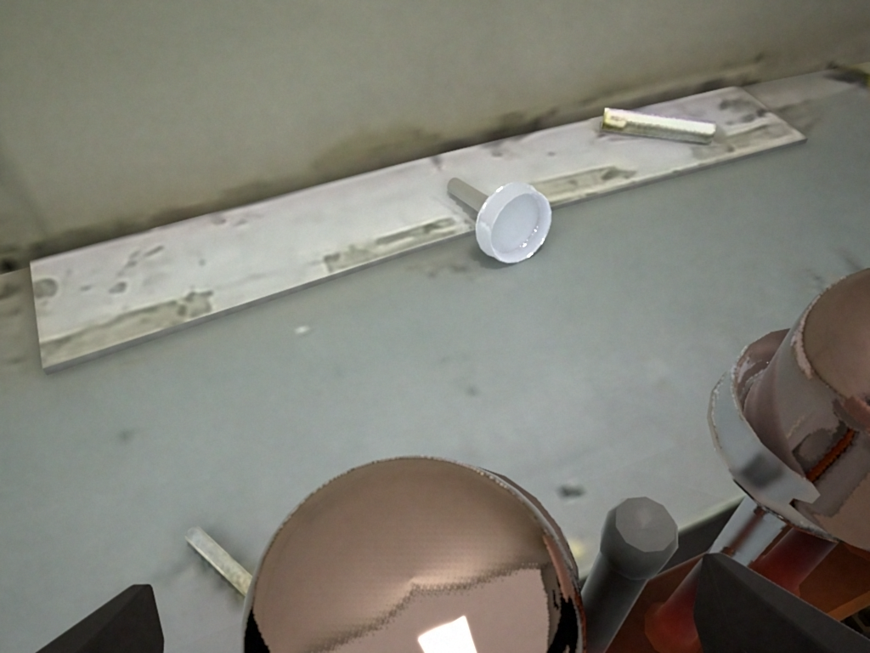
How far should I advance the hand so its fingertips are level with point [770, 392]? 0.048 metres
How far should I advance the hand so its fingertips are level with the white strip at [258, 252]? 0.365 metres
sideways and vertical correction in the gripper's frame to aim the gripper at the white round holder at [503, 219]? right 0.056 metres; down 0.026 metres
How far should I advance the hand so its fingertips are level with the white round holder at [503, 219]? 0.355 metres
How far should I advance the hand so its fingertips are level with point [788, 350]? 0.045 metres
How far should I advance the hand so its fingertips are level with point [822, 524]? 0.030 metres
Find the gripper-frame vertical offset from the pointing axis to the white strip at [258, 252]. down 0.050 metres
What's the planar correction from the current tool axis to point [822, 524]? right 0.085 metres; down 0.011 metres
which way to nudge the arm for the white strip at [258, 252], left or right left
